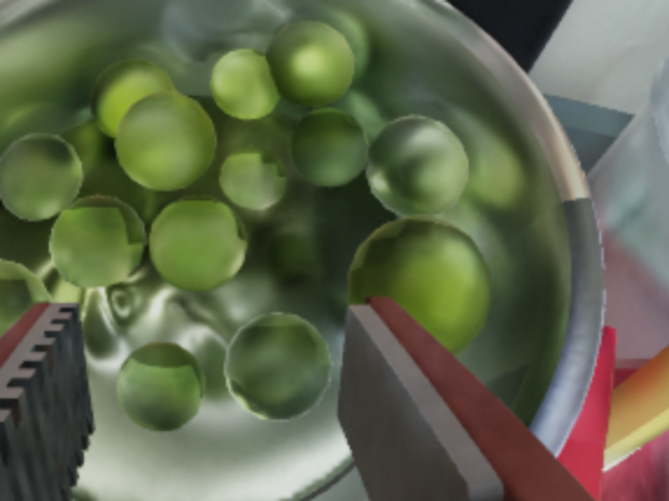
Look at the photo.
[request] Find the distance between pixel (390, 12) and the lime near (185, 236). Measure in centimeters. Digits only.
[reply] 7.8
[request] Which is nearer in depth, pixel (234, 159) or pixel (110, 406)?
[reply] pixel (110, 406)
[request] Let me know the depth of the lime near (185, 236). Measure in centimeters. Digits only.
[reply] 11.7
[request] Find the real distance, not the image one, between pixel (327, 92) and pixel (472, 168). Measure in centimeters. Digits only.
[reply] 4.3
